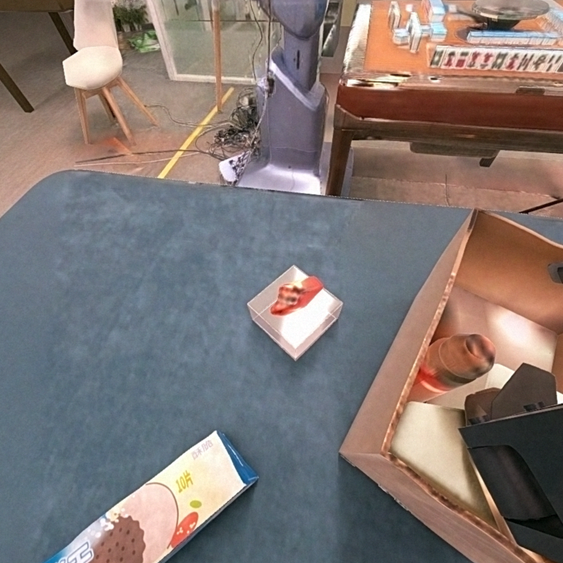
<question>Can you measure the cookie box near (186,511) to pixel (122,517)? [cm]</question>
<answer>roughly 5.3 centimeters</answer>
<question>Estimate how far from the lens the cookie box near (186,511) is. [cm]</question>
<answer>About 20.3 centimeters from the camera.</answer>
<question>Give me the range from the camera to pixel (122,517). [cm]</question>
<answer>20.4 centimeters, roughly.</answer>
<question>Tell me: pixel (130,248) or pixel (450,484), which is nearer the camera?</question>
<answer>Pixel (450,484) is closer to the camera.</answer>
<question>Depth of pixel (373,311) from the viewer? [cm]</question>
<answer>Its depth is about 35.2 centimeters.</answer>
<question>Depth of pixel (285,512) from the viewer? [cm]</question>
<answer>About 23.7 centimeters.</answer>
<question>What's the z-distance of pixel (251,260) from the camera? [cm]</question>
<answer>Depth: 40.8 centimeters.</answer>
